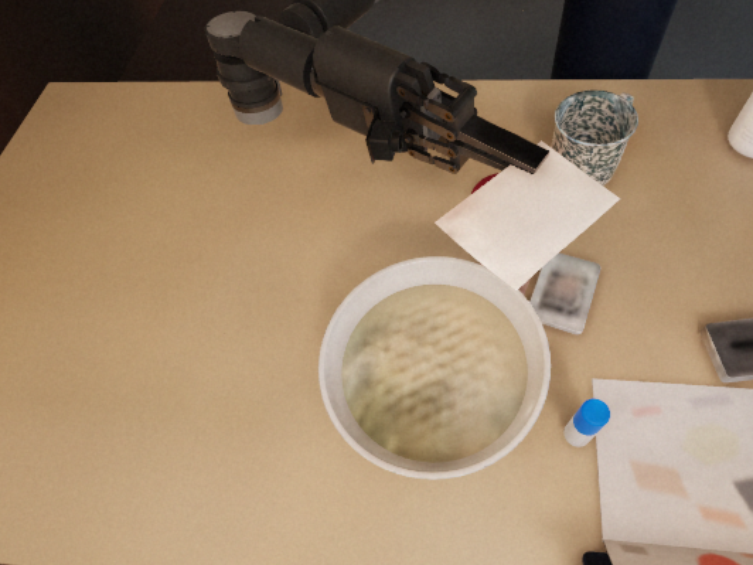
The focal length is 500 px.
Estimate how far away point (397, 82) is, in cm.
38.5
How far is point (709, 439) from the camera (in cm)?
46.9
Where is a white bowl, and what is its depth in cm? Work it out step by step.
Position in the image: (455, 368)
Edge pixels: (355, 288), (513, 447)
Span in pixels = √((513 - 355)² + (447 - 288)²) = 224 px
Actual span ≈ 20.3 cm
Distance from the camera = focal length · actual span / span in pixels = 500 · 20.3 / 224 = 45.3 cm
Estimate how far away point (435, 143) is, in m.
0.408
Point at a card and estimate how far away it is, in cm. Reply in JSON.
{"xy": [530, 206], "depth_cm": 35.8}
